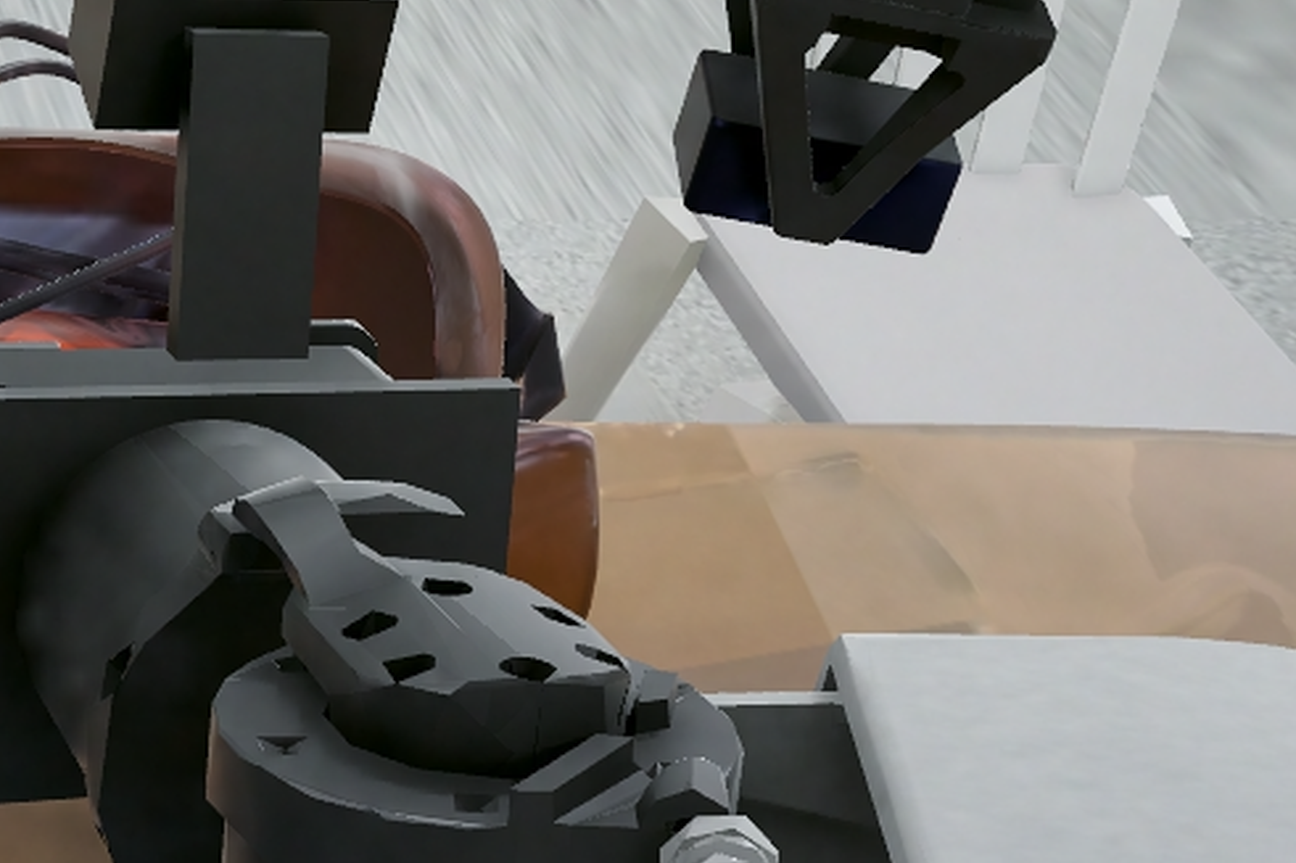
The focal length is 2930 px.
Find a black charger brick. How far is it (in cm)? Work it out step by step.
Position in the image: (732, 101)
Edges: (709, 50), (726, 218)
Span in the image = √((726 − 709)² + (218 − 50)²) = 169 px
Actual span ≈ 4.1 cm
Depth = focal length × actual span ÷ span in the image = 2930 × 4.1 ÷ 169 = 71.1 cm
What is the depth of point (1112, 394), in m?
2.17
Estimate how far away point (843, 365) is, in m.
2.10
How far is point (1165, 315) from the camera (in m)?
2.28
